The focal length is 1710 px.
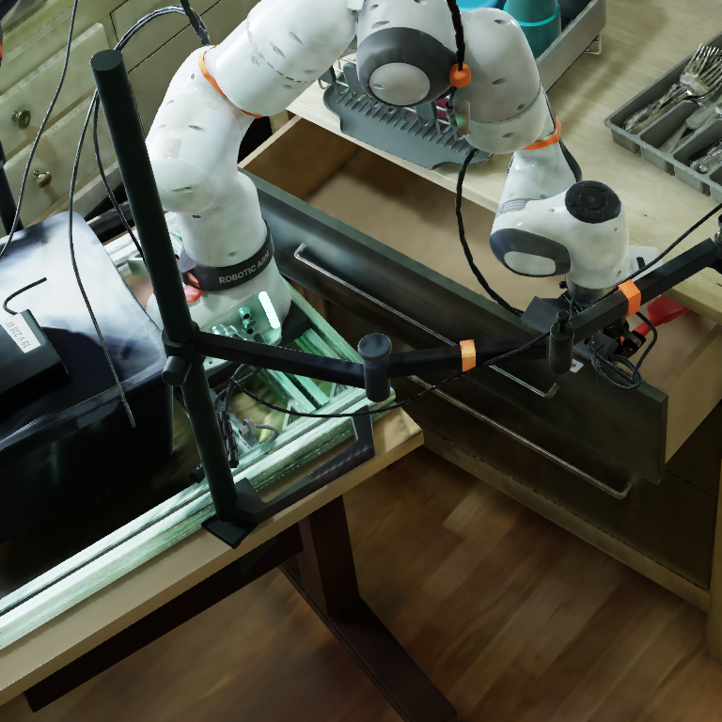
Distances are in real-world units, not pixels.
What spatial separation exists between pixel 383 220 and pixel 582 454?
1.662ft

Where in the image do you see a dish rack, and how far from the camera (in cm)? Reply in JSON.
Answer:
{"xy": [566, 51], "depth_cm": 251.0}

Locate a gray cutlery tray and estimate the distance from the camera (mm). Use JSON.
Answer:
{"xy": [667, 164], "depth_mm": 2425}

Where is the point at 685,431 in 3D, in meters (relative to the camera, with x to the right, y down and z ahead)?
(0.457, 0.100, 2.401)

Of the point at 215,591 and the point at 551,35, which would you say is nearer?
the point at 215,591

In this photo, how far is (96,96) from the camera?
224.8 cm

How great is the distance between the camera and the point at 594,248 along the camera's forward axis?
2.167m

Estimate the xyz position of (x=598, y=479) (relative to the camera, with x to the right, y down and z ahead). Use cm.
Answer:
(39.4, 19.7, 283.0)

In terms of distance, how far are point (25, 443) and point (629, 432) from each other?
81.3 centimetres

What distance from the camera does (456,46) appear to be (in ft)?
6.325

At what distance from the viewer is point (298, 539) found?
2367mm

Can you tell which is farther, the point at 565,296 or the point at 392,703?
the point at 392,703

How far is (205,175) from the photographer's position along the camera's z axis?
2048 millimetres

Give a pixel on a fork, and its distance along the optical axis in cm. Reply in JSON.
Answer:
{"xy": [680, 81], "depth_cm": 252.6}

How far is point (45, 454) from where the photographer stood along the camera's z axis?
84.51 inches

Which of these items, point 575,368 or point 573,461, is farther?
point 573,461

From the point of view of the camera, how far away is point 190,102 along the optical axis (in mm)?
2086

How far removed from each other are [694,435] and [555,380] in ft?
0.994

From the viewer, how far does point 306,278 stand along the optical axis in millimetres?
2668

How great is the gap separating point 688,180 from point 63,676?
109.9cm
